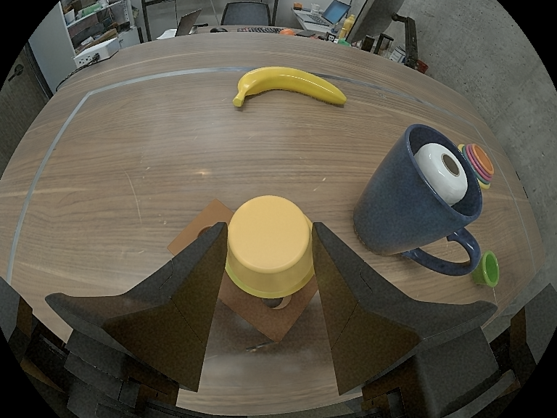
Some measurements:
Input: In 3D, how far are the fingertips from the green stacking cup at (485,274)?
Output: I estimate 28.2 cm.
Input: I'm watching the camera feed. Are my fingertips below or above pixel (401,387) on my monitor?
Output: The fingertips appear above pixel (401,387) in the photo.
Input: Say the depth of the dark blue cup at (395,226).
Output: Roughly 13.3 cm from the viewpoint.
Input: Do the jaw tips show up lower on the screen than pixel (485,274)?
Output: No.
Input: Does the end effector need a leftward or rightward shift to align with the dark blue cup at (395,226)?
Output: Confirmed: right.
